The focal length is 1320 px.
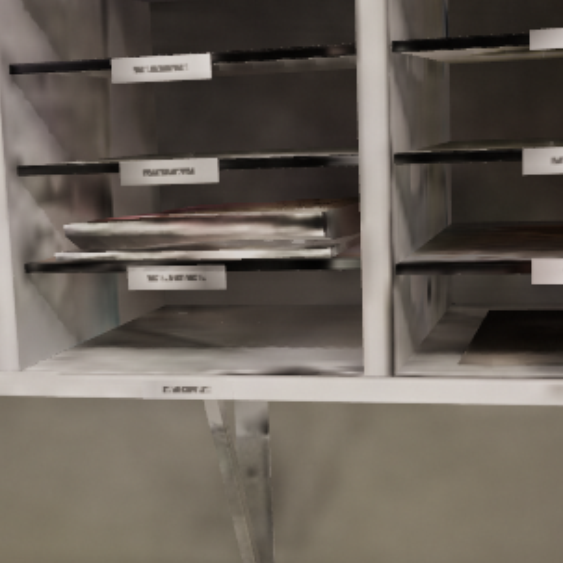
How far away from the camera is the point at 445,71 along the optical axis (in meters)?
1.03

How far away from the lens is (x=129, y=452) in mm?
1179

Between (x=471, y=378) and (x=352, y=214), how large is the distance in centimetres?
16.3

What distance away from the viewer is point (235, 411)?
1.15m

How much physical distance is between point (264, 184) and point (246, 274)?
77 mm

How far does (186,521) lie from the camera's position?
1.18 metres

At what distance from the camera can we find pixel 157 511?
1.18 meters

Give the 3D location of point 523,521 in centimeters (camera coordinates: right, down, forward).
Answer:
(20.1, 20.0, 110.3)

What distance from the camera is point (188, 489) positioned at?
1170 millimetres

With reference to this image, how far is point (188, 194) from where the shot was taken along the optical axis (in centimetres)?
112.7

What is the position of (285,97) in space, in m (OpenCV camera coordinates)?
(0.003, -0.151, 1.097)

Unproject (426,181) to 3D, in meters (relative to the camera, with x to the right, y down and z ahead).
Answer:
(0.100, -0.069, 0.928)

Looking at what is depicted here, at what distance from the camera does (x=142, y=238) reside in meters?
0.84

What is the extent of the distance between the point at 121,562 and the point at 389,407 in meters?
0.29

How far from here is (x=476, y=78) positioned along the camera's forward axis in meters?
1.06

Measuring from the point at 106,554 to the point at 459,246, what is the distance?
0.50 meters
